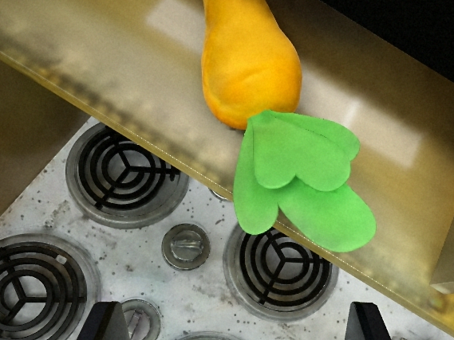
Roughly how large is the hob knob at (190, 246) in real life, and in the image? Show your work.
Physical size ~ 3.4 cm
Edges: (170, 246), (203, 246)
Size in the image = 203 - 170 = 33 px
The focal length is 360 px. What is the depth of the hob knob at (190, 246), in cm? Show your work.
Distance = focal length * physical size / size in the image = 360 * 3.4 / 33 = 37.1 cm
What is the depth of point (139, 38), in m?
0.178
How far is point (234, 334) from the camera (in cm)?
37.8
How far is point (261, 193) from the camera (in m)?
0.124
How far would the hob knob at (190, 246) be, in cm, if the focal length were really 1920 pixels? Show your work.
Distance = focal length * physical size / size in the image = 1920 * 3.4 / 33 = 197.8 cm
